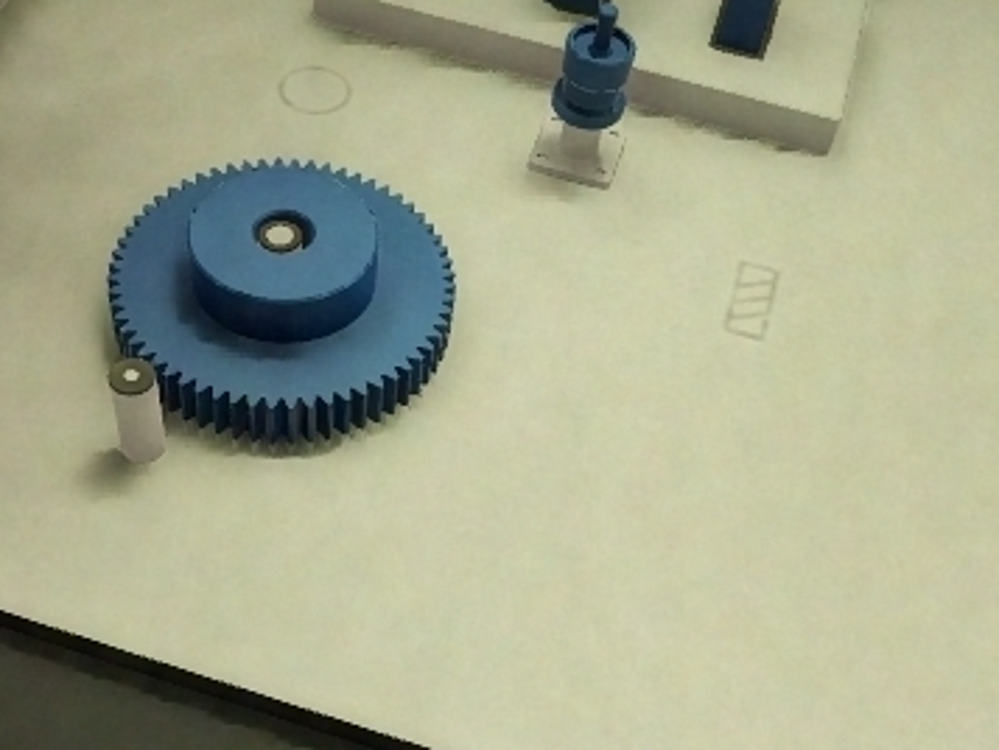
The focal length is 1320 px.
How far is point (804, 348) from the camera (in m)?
0.251
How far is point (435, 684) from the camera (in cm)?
20.7
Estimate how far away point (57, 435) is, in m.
0.228
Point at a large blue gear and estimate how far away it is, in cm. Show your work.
Location: (284, 337)
Edge pixels: (107, 275), (450, 324)
Size in the image = √((450 - 107)² + (324 - 275)²) = 346 px
True size ≈ 6.2 cm
Distance = focal length · true size / size in the image = 1320 · 6.2 / 346 = 23.7 cm
